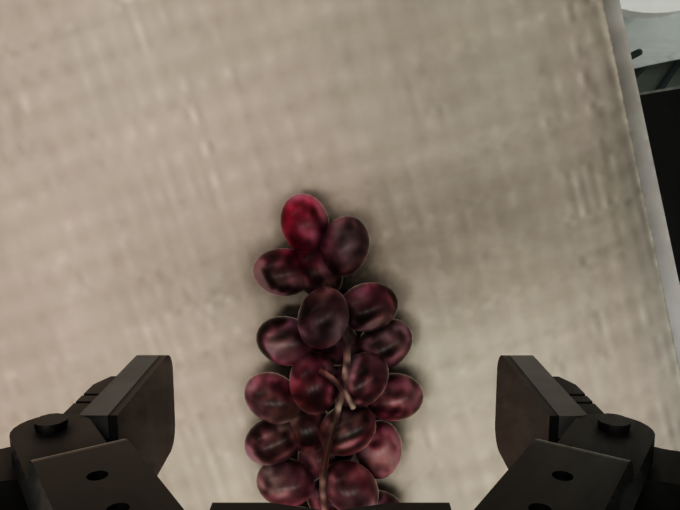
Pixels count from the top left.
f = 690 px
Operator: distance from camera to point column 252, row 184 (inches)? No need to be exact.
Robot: I'd say 10 inches.
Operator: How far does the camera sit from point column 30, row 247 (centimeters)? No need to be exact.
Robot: It's about 25 centimeters away.
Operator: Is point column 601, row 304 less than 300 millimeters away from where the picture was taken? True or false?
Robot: True.
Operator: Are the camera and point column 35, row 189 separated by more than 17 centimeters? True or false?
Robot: True.
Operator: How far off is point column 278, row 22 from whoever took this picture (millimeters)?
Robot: It's about 235 millimeters away.
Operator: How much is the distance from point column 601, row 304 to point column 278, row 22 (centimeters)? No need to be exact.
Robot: About 15 centimeters.
